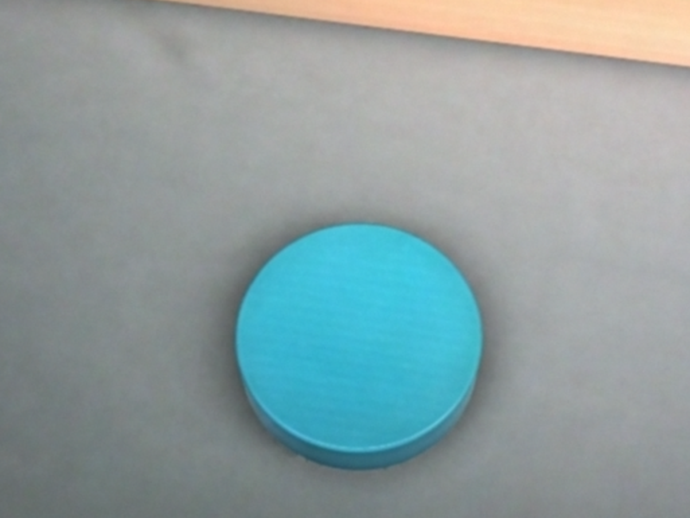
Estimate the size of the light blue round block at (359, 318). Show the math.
Physical span ~ 5.3 cm
Endpoints: (359, 223), (359, 470)
Apparent span = 470 - 223 = 247 px
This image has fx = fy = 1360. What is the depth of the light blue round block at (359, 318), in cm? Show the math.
Depth = focal length * physical span / apparent span = 1360 * 5.3 / 247 = 29.2 cm
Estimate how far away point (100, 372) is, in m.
0.295
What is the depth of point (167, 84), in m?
0.320
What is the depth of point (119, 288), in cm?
30.2
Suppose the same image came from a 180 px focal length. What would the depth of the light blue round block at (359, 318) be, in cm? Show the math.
Depth = focal length * physical span / apparent span = 180 * 5.3 / 247 = 3.9 cm
